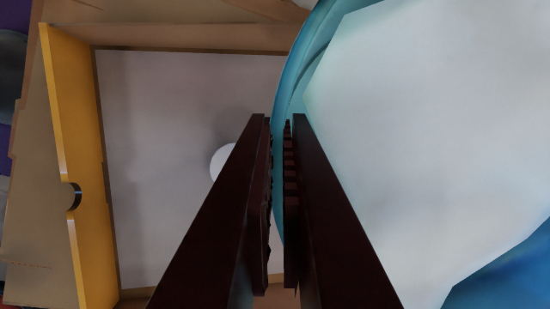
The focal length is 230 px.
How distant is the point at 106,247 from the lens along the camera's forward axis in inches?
8.39

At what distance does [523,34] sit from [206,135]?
204 millimetres

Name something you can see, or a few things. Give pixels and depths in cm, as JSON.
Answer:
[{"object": "cardboard pizza box", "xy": [85, 224], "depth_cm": 18.7}, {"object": "flat brown cardboard boxes", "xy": [27, 70], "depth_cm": 19.4}]

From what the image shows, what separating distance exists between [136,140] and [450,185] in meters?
0.227

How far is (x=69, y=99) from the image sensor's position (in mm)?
173

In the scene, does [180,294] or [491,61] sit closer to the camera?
[180,294]

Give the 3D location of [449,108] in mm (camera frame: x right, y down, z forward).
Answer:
(55, -15, 74)

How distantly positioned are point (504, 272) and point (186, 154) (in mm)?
225

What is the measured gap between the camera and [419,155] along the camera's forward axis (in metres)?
0.075

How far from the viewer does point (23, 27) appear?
0.630 m

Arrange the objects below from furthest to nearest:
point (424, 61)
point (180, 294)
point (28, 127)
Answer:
point (28, 127), point (424, 61), point (180, 294)

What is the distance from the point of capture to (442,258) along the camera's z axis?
0.095 m

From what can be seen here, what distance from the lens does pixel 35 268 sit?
0.217 meters

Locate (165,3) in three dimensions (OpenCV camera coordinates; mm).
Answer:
(-95, -131, 201)

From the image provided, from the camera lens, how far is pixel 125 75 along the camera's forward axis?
0.201m

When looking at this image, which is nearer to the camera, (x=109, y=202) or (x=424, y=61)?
(x=424, y=61)

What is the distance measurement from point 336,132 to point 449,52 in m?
0.044

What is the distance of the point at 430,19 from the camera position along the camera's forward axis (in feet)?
0.233
